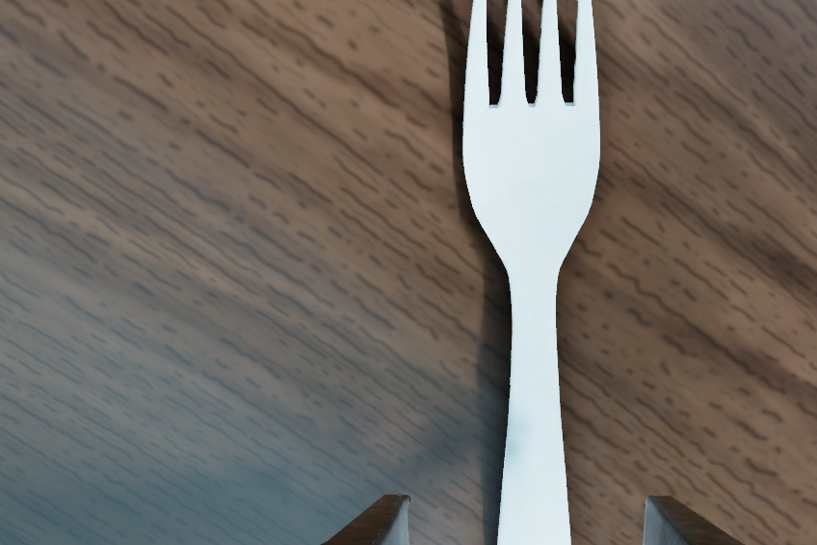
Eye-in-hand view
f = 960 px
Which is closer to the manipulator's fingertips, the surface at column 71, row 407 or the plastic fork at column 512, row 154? The plastic fork.
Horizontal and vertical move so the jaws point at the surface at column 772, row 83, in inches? Right: 1.9 inches and up: 3.0 inches.
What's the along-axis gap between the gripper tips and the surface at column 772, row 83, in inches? 1.4 inches.
